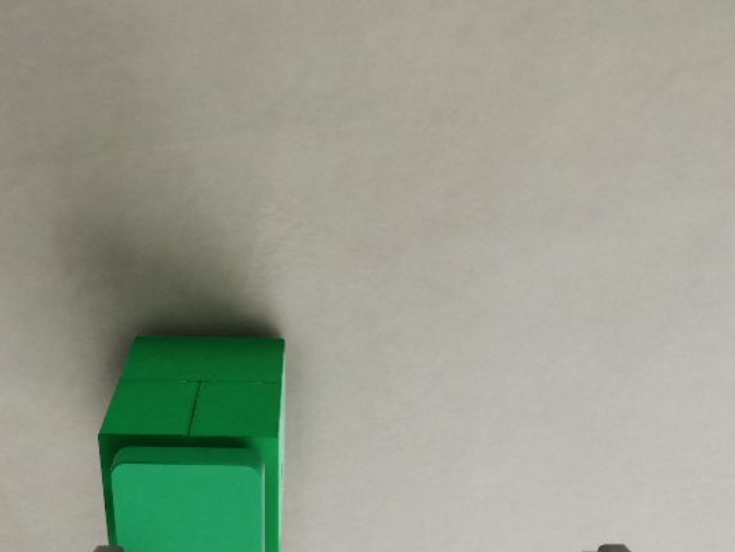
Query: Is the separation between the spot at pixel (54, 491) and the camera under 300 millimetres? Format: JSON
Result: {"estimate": true}
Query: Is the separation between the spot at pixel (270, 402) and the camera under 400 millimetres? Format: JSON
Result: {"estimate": true}
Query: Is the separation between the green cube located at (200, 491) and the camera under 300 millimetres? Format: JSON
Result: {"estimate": true}
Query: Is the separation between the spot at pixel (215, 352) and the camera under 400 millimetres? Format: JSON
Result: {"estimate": true}
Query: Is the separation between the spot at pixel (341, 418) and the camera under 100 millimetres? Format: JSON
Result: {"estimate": false}
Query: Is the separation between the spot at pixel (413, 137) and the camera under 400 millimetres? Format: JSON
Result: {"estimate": true}
